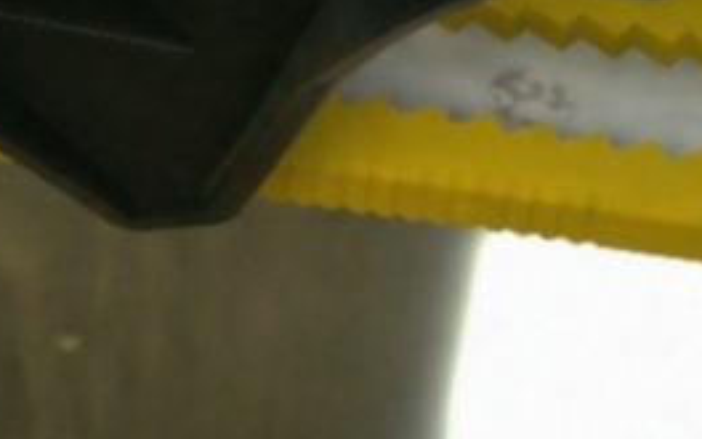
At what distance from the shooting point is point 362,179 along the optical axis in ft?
1.904

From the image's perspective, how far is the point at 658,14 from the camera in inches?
23.11

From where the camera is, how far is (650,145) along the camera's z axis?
581mm

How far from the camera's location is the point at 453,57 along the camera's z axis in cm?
58.9

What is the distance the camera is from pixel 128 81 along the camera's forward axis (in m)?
0.559

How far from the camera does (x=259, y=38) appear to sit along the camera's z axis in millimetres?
548

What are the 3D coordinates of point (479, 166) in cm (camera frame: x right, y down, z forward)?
(1.1, -0.5, 58.0)

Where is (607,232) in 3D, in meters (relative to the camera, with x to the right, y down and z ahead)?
(0.022, 0.001, 0.582)

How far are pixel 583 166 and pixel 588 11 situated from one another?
15 millimetres

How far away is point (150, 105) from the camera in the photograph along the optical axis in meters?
0.563

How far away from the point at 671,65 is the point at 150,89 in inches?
2.12

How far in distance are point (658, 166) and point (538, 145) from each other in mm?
11

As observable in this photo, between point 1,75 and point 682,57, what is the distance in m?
0.065

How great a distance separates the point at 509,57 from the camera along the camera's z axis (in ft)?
1.934

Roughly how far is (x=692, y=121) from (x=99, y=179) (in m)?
0.053

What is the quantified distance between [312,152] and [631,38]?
3.1 centimetres

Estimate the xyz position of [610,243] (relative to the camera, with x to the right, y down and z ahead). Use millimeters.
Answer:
(23, 2, 584)

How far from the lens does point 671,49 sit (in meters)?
0.586
